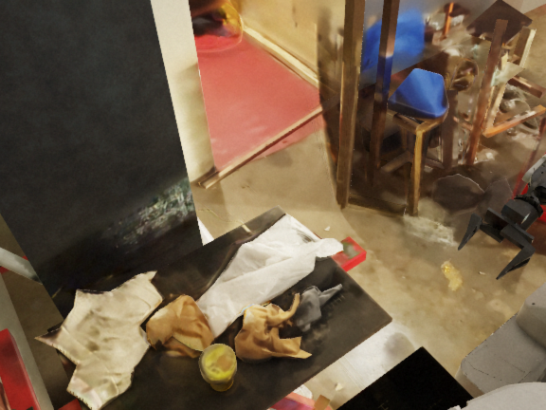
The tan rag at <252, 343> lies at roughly 1022 mm from the camera.
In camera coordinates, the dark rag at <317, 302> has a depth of 1096 mm.
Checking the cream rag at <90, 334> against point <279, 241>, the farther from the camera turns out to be point <279, 241>.
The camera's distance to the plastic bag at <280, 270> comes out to 1151 mm.
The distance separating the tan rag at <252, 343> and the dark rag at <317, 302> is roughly 164 mm.
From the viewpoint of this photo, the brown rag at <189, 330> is 1063 mm away.
